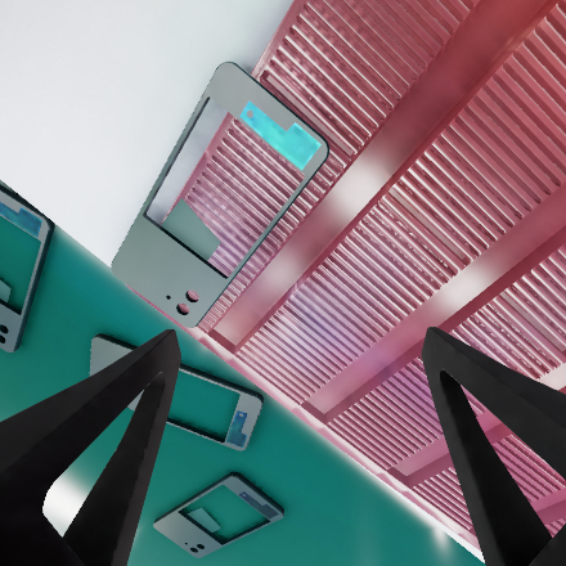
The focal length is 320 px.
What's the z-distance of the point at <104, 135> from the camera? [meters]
0.210 meters
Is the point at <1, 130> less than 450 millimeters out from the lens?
yes
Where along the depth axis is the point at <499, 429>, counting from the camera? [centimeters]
23.8 centimeters
